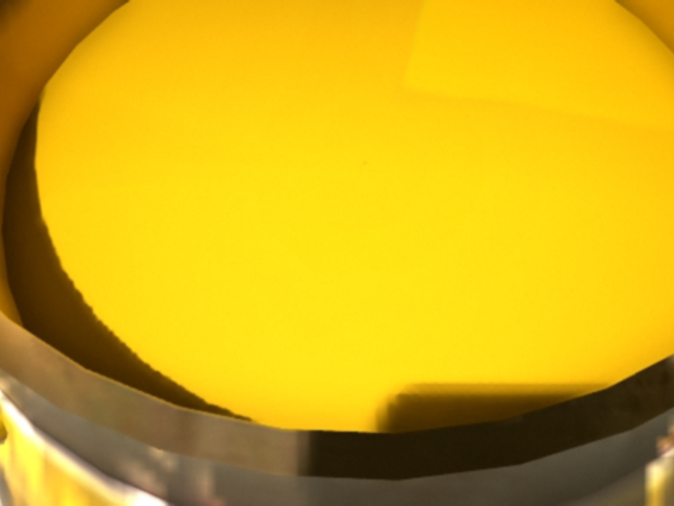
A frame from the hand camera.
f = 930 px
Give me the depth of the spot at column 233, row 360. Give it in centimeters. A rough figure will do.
7 centimeters.

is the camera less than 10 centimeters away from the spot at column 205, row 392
Yes.

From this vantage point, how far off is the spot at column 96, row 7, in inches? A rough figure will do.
4 inches.

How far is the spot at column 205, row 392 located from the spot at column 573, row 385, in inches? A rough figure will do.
1 inch.

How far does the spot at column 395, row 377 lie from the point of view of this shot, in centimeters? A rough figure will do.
7 centimeters.

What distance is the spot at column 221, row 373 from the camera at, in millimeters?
73 millimeters.

